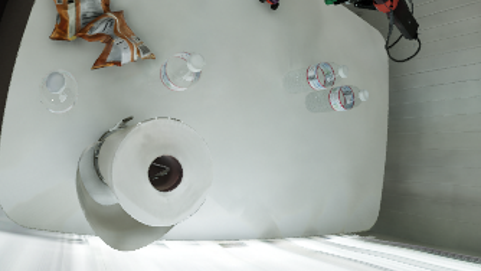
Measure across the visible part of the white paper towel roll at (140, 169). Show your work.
Physical size ≈ 13.1 cm
Opposite edges: (120, 129), (170, 229)
Size in the image = sqrt((170 - 120)^2 + (229 - 129)^2) = 112 px
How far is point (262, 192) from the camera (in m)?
0.729
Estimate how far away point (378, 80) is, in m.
1.019
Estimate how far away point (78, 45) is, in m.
0.507
